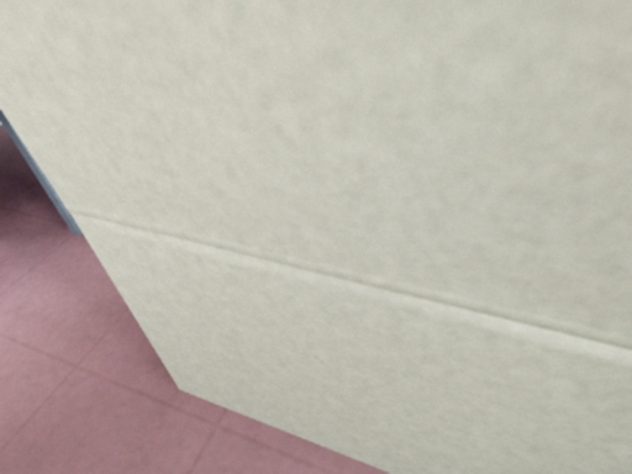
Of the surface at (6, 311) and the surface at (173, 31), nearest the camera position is the surface at (173, 31).
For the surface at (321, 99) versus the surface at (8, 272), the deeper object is the surface at (8, 272).
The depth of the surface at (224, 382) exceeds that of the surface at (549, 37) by 85 centimetres.
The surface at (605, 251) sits 47 centimetres from the camera.
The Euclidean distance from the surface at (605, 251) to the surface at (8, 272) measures 225 centimetres.
